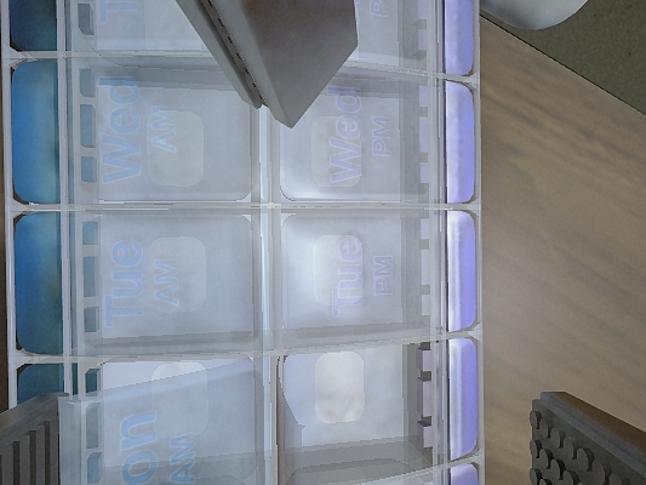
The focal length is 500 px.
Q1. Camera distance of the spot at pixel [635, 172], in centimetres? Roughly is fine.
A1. Looks like 16 centimetres.

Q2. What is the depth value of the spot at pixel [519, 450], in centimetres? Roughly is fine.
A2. It's 15 centimetres away.

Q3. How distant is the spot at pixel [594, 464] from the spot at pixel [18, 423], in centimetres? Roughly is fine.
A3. Around 8 centimetres.

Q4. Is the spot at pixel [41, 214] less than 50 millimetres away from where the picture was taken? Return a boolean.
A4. false

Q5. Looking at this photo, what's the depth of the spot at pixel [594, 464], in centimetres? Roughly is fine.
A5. Its depth is about 7 centimetres.

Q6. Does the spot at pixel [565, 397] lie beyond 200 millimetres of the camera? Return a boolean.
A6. false

